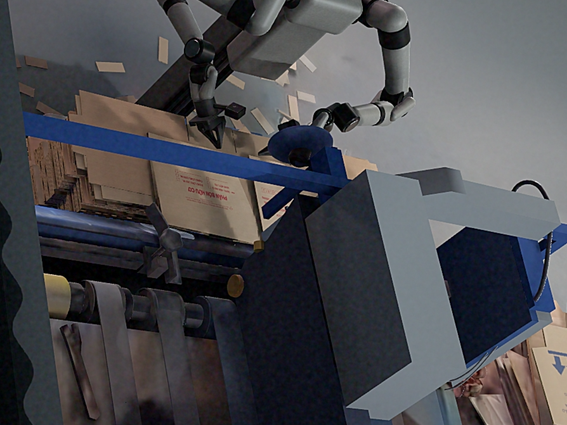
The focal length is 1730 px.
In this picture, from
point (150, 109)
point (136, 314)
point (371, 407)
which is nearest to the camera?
point (371, 407)

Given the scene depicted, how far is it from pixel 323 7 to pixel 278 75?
36.3cm

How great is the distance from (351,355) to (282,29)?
119.9 centimetres

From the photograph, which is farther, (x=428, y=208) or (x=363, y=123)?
(x=363, y=123)

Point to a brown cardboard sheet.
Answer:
(118, 195)

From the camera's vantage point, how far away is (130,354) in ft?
13.278

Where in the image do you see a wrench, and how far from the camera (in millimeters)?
(86, 394), 3909 millimeters

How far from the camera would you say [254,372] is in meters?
4.170

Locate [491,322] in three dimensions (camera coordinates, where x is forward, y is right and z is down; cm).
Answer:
(456.2, 55.0, 29.2)

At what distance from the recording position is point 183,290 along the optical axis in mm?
4575

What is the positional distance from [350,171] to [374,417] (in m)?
1.052

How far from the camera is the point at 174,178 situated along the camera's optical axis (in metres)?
4.398

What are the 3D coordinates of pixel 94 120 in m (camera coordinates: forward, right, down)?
(4.351, -0.475, -0.233)

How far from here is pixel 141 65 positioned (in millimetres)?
6084

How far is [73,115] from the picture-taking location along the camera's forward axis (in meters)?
4.314

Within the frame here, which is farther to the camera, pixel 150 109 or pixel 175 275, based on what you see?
pixel 150 109

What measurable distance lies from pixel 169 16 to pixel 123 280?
699 millimetres

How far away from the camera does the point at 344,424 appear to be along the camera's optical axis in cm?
386.3

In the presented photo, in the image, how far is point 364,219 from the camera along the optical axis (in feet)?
12.880
